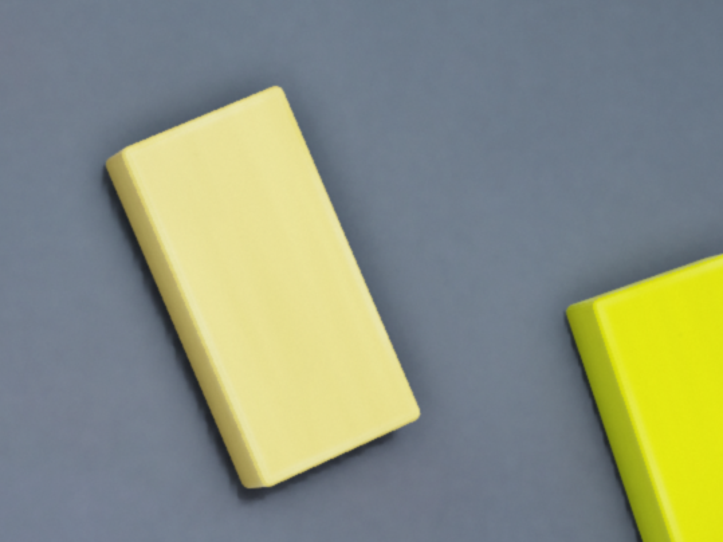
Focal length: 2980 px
The distance between the camera and the pale yellow block seen at 267,319 comes out to 0.50 m.
The real-world distance between the pale yellow block seen at 267,319 and the bright yellow block seen at 686,450 is approximately 0.08 m.
The picture puts the bright yellow block seen at 686,450 at a depth of 0.52 m.
Looking through the camera, the spot at 655,387 is about 0.52 m away.
Taking depth into account, the spot at 692,303 and the spot at 665,541 are 0.04 m apart.
Measured from the camera, the spot at 224,399 is 0.50 m away.
